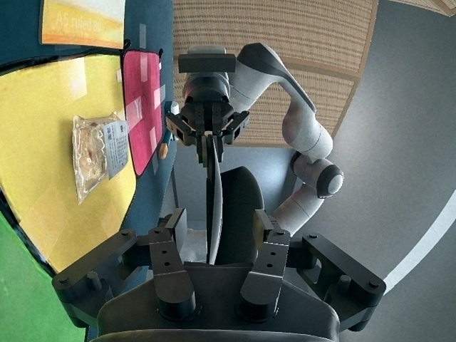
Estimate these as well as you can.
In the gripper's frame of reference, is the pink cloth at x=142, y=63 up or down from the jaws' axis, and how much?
Up 23.7 cm.
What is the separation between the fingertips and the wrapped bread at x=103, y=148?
16.3 cm.
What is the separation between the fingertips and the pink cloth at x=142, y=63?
43.5 cm.
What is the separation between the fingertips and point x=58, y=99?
20.7 cm.
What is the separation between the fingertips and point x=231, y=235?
12.3 cm.
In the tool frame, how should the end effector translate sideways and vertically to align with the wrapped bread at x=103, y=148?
Left 13.6 cm / up 5.3 cm.
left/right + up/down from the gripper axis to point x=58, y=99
Left 17.1 cm / up 11.1 cm.
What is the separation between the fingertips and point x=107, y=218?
22.8 cm.
